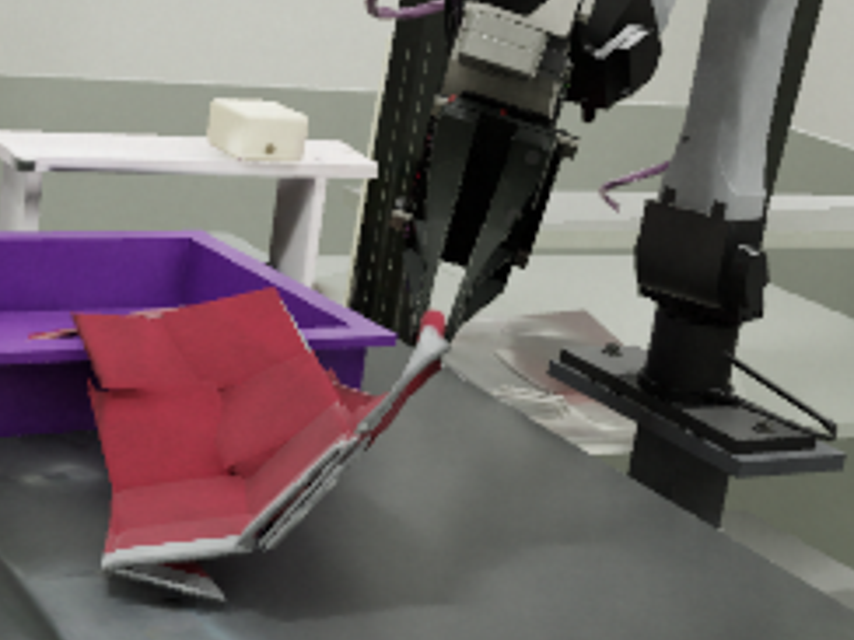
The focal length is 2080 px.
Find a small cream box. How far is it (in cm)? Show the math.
Location: (257, 134)
Opposite edges: (210, 127), (307, 134)
Apparent span = √((307 − 210)² + (134 − 127)²) = 97 px
Physical span ≈ 8.1 cm
Distance = focal length × physical span / apparent span = 2080 × 8.1 / 97 = 173.7 cm
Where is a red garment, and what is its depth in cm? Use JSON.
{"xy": [183, 491], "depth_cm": 119.2}
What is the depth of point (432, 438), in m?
1.408
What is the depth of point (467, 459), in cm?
137.5
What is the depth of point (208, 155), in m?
1.675
